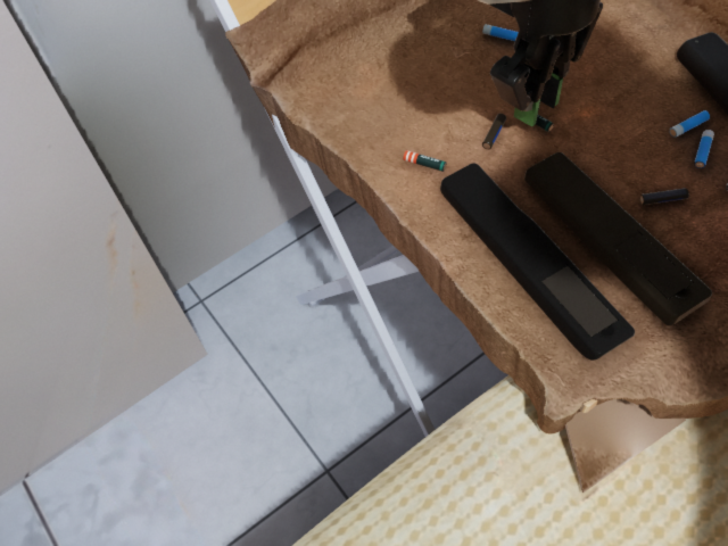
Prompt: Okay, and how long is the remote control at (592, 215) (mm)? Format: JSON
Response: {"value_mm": 200}

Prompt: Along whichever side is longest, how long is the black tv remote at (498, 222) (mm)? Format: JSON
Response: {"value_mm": 226}

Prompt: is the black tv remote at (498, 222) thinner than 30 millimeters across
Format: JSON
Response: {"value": false}

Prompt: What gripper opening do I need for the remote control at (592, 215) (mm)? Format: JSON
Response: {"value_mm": 49}

